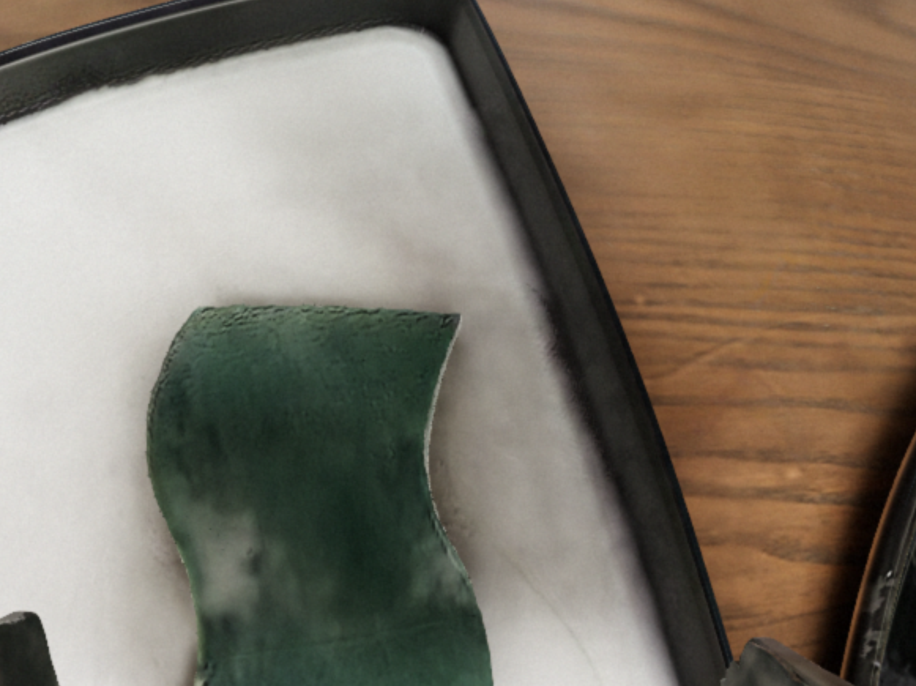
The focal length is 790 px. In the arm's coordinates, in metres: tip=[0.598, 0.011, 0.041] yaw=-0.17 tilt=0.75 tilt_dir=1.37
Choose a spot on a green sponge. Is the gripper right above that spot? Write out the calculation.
Green sponge: pixel (260, 521)
Going straight down, the gripper lands at: (387, 668)
Offset right in the picture ≈ -0.028 m
Offset up in the picture ≈ 0.030 m
Picture right, in the arm's axes = (cos(yaw), sin(yaw)) = (cos(-0.17), sin(-0.17)) = (0.986, -0.169)
Picture up, in the arm's axes = (-sin(yaw), cos(yaw)) = (0.169, 0.986)
Move = offset right × picture right + offset up × picture up = -0.028 × (0.986, -0.169) + 0.030 × (0.169, 0.986) = (-0.023, 0.034) m
Target = tip + move = (0.598, 0.011) + (-0.023, 0.034) = (0.575, 0.045) m
Distance to move = √((-0.023)² + 0.034²) = 0.041 m
Lined up (within 0.02 m)? 0.041 ≥ 0.02, so no
